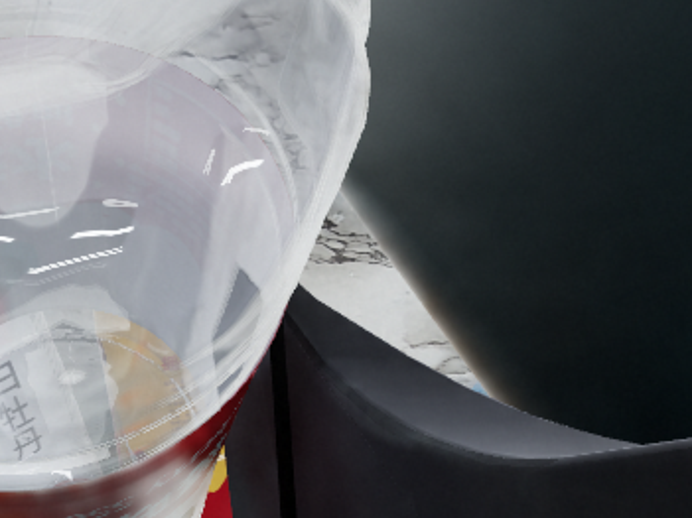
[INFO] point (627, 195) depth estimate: 0.133 m.
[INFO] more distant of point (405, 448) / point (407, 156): Point (407, 156).
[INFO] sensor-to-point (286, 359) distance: 0.103 m.
